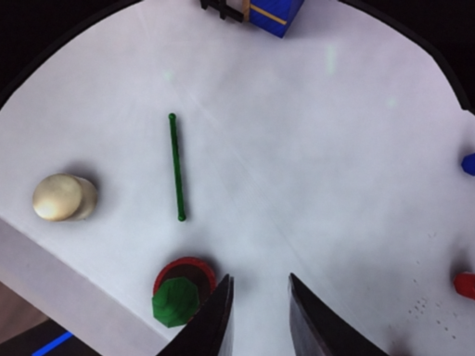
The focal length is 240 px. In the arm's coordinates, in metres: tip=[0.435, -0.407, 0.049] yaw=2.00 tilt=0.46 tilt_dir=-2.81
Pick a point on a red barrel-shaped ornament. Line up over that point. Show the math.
Red barrel-shaped ornament: at (467, 283)
Spot straight below the gripper: (252, 263)
Offset right in the picture ~ 0.137 m
Offset up in the picture ~ -0.010 m
Picture right, in the arm's axes = (cos(yaw), sin(yaw)) = (cos(2.00), sin(2.00)) = (-0.416, 0.909)
Picture up, in the arm's axes = (-sin(yaw), cos(yaw)) = (-0.909, -0.416)
Move = offset right * picture right + offset up * picture up = 0.137 * (-0.416, 0.909) + (-0.010) * (-0.909, -0.416) = (-0.048, 0.129) m
Target = tip + move = (0.435, -0.407) + (-0.048, 0.129) = (0.387, -0.278) m
Distance to move = sqrt((-0.048)**2 + 0.129**2) = 0.138 m
Lined up to begin with (within 0.02 m)? 0.138 >= 0.02, so no
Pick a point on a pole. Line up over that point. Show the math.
Pole: at (173, 120)
Spot straight below the gripper: (252, 263)
Offset right in the picture ~ -0.057 m
Offset up in the picture ~ 0.100 m
Picture right, in the arm's axes = (cos(yaw), sin(yaw)) = (cos(2.00), sin(2.00)) = (-0.416, 0.909)
Picture up, in the arm's axes = (-sin(yaw), cos(yaw)) = (-0.909, -0.416)
Move = offset right * picture right + offset up * picture up = -0.057 * (-0.416, 0.909) + 0.100 * (-0.909, -0.416) = (-0.067, -0.093) m
Target = tip + move = (0.435, -0.407) + (-0.067, -0.093) = (0.368, -0.500) m
Distance to move = sqrt((-0.067)**2 + (-0.093)**2) = 0.115 m
Lined up to begin with (within 0.02 m)? 0.115 >= 0.02, so no
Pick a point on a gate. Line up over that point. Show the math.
Gate: at (234, 15)
Spot straight below the gripper: (252, 263)
Offset right in the picture ~ -0.015 m
Offset up in the picture ~ 0.179 m
Picture right, in the arm's axes = (cos(yaw), sin(yaw)) = (cos(2.00), sin(2.00)) = (-0.416, 0.909)
Picture up, in the arm's axes = (-sin(yaw), cos(yaw)) = (-0.909, -0.416)
Move = offset right * picture right + offset up * picture up = -0.015 * (-0.416, 0.909) + 0.179 * (-0.909, -0.416) = (-0.156, -0.088) m
Target = tip + move = (0.435, -0.407) + (-0.156, -0.088) = (0.279, -0.495) m
Distance to move = sqrt((-0.156)**2 + (-0.088)**2) = 0.179 m
Lined up to begin with (within 0.02 m)? 0.179 >= 0.02, so no
